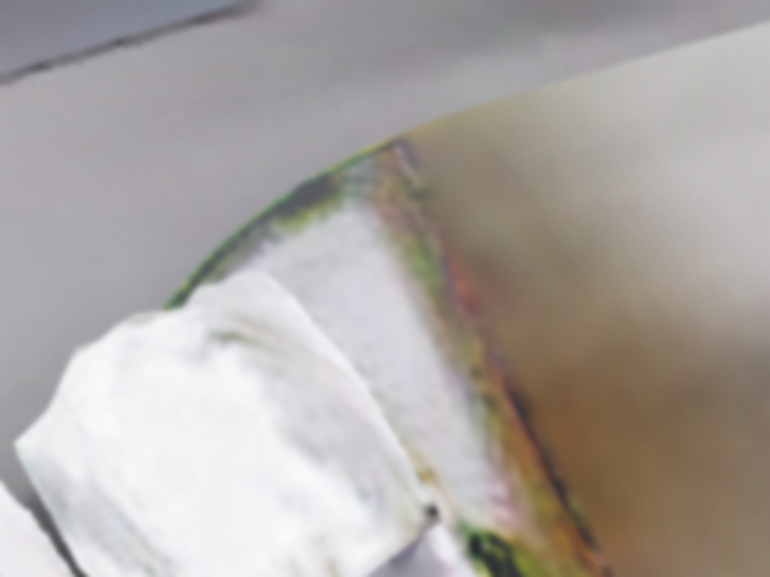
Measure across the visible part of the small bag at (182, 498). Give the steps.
Actual size ≈ 3.2 cm
Endpoints: (77, 562), (367, 388)
Size in the image = √((367 − 77)² + (562 − 388)²) = 338 px
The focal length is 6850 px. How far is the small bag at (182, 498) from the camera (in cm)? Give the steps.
Distance = focal length × actual size ÷ size in the image = 6850 × 3.2 ÷ 338 = 64.9 cm
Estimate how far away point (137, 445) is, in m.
0.641
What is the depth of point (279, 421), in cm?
64.0
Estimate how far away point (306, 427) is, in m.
0.639
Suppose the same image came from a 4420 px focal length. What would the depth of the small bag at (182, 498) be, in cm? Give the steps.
Distance = focal length × actual size ÷ size in the image = 4420 × 3.2 ÷ 338 = 41.8 cm
